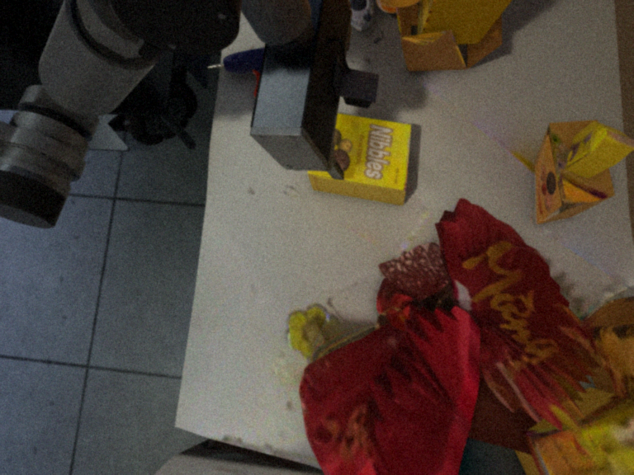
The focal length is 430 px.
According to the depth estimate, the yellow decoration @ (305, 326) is fifty-four centimetres from the camera.
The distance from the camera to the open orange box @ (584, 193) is forty-eight centimetres.
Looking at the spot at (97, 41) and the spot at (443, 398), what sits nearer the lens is the spot at (97, 41).
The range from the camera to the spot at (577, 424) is forty-one centimetres.
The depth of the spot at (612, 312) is forty-eight centimetres.
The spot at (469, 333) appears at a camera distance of forty-four centimetres.
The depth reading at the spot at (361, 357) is forty-six centimetres.
